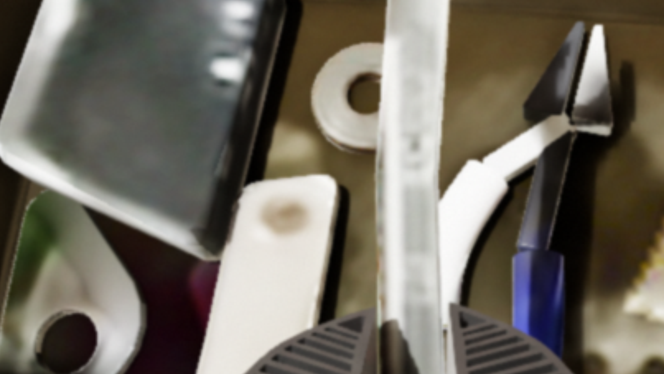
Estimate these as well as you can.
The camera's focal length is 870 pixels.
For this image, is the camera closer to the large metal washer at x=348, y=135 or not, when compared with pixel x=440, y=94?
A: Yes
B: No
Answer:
B
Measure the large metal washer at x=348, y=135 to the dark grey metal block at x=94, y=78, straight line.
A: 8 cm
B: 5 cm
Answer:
A
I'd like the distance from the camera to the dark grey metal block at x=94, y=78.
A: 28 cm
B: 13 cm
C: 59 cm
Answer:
A
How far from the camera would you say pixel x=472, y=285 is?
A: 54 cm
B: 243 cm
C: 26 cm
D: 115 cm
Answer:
C
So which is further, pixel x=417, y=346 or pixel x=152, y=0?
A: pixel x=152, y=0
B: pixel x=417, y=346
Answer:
A
